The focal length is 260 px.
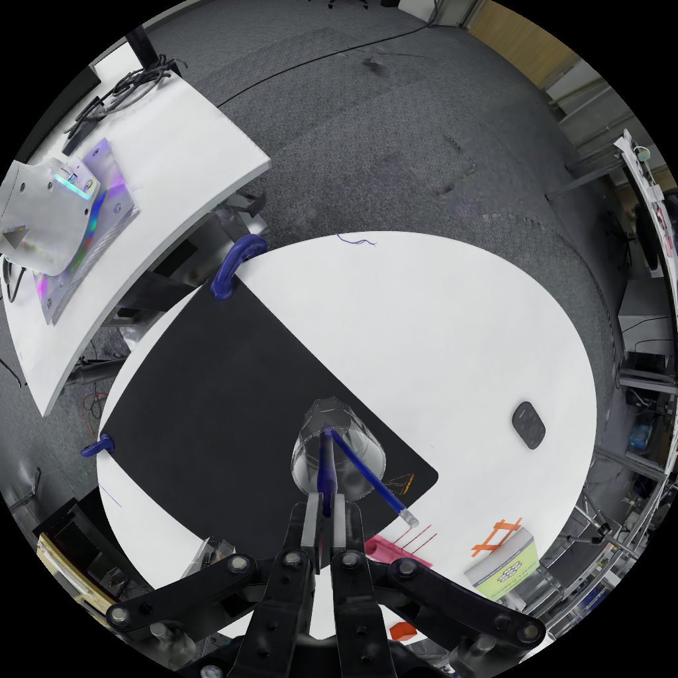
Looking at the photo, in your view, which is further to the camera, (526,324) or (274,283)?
(526,324)

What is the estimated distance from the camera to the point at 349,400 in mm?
310

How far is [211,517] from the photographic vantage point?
0.30m

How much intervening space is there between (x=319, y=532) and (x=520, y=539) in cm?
63.4

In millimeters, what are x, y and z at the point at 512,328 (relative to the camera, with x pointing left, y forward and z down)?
(-271, 335, -17)

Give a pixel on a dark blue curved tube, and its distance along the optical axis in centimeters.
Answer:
(223, 283), 26.8 centimeters

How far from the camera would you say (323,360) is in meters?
0.31

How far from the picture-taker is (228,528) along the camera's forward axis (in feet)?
0.98

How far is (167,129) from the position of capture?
0.24 m

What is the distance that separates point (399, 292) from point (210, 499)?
0.40 m

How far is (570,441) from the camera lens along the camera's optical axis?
1.232 ft

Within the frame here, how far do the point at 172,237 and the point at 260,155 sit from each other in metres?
0.15

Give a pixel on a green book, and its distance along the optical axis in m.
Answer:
[508, 557], 0.332 m

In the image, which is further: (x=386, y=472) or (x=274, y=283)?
(x=386, y=472)

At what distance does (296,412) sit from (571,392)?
1.756ft

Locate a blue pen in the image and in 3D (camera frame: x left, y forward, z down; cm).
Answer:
(343, 445), at (-0.4, 24.2, 10.7)

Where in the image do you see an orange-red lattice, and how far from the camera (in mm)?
[501,525], 364 mm

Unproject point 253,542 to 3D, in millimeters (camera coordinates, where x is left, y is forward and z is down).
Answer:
(136, 302, 325)

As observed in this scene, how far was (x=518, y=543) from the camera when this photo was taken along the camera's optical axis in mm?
344

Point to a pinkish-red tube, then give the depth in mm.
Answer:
[381,548], 310 mm

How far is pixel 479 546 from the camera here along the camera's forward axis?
1.189 feet

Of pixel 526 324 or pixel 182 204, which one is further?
pixel 526 324

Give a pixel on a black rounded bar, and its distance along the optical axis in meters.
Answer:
(524,426), 0.339 meters
